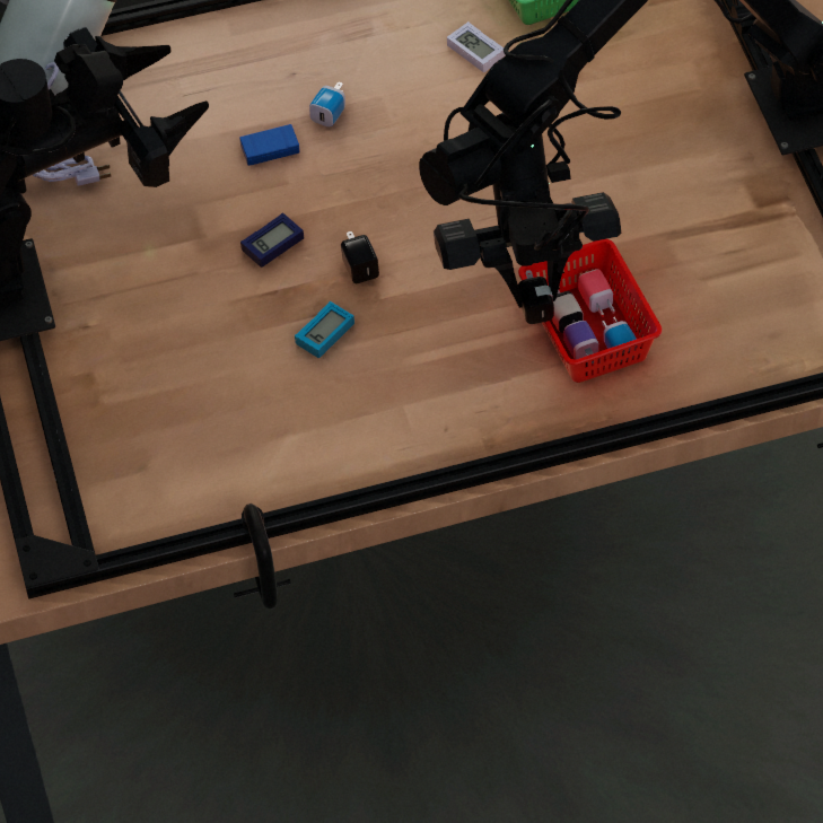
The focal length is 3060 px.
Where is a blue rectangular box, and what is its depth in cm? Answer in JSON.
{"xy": [250, 146], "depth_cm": 341.0}
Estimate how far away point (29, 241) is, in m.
3.312
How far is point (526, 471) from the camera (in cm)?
314.1
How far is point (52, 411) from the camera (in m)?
3.175
